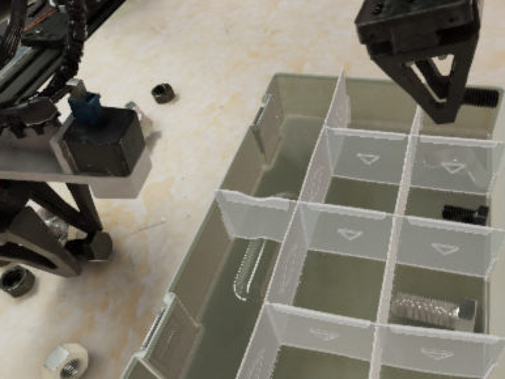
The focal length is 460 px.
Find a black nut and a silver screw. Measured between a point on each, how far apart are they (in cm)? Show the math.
Black nut: at (24, 288), depth ~ 34.2 cm
Silver screw: at (449, 315), depth ~ 27.8 cm
Difference in the image plane ~ 29.6 cm
Depth difference = 34.2 - 27.8 = 6.4 cm
Straight-line distance = sqrt(difference in the image plane**2 + depth difference**2) = sqrt(29.6**2 + 6.4**2) = 30.3 cm
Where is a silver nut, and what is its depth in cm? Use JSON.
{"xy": [77, 354], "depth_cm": 29.1}
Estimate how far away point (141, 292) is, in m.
0.34
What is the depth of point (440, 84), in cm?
35.0
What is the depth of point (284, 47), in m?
0.53
